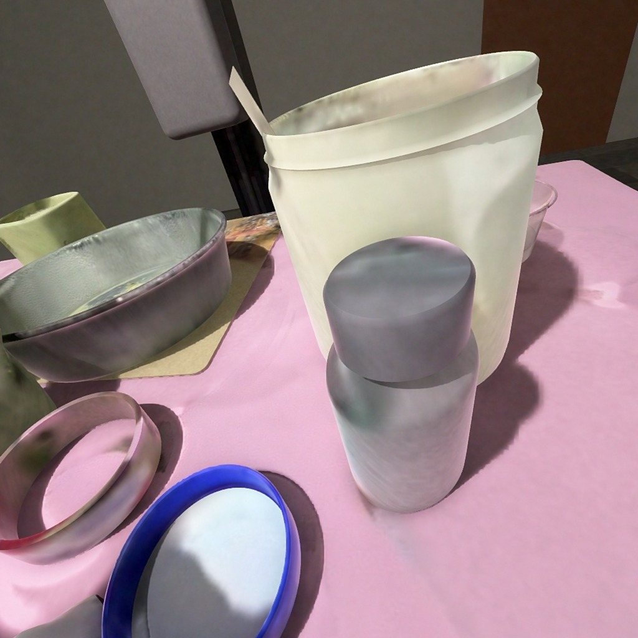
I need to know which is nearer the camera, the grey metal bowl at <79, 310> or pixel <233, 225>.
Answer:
The grey metal bowl at <79, 310>.
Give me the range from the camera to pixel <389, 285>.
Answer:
Around 3.4 inches.
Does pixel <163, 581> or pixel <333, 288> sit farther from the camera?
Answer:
Pixel <163, 581>.
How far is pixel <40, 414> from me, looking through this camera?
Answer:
Around 8.3 inches.
